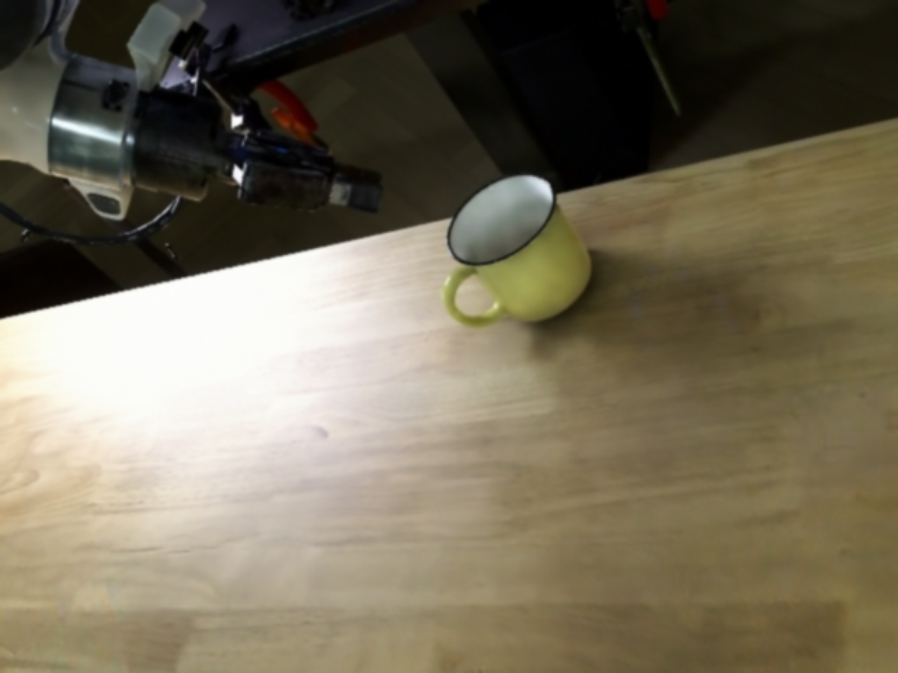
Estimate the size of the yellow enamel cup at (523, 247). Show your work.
Real span ≈ 11.4 cm
Edges: (442, 289), (571, 224)
Apparent span = √((571 − 442)² + (289 − 224)²) = 144 px
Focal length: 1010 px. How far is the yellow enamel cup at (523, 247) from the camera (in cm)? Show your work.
Distance = focal length × real span ÷ apparent span = 1010 × 11.4 ÷ 144 = 80.0 cm
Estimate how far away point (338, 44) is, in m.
1.112
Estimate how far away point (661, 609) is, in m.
0.623
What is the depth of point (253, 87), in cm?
121.9
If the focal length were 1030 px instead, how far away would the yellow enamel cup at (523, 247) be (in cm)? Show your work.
Distance = focal length × real span ÷ apparent span = 1030 × 11.4 ÷ 144 = 81.5 cm
